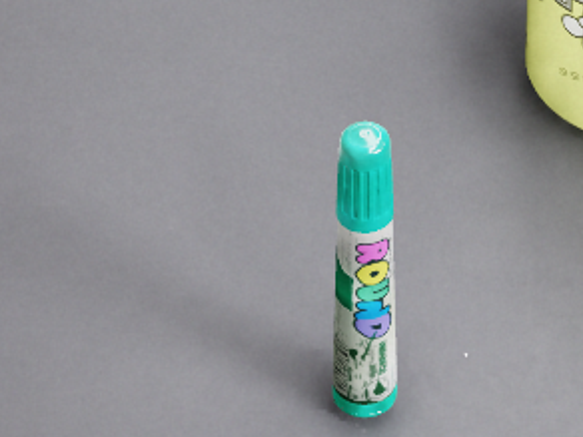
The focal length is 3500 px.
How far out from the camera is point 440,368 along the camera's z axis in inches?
43.95

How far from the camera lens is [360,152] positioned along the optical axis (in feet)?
3.336

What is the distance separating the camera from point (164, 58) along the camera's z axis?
3.987 feet

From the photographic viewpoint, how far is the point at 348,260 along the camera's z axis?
1.050 meters

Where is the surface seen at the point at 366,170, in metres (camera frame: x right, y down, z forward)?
(0.022, -0.014, 1.020)

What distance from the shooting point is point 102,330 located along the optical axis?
44.47 inches

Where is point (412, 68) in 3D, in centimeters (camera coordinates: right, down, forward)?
(4.2, -5.2, 121.0)

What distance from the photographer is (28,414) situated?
1.106 metres

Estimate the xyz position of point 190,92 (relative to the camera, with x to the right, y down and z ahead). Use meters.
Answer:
(-0.035, -0.043, 1.204)

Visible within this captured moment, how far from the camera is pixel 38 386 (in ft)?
3.653

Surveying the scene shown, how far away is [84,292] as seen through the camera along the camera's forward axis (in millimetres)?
1141

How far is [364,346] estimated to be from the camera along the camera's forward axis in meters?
1.074
